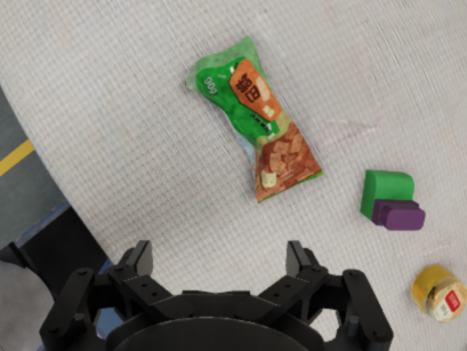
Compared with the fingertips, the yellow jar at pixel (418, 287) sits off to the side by 319 millimetres right.
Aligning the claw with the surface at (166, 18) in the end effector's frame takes 71 millimetres left and 206 millimetres up.
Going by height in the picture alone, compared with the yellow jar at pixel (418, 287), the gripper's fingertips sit higher.
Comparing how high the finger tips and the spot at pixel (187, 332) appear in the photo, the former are higher.
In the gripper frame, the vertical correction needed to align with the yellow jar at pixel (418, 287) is 179 millimetres down.
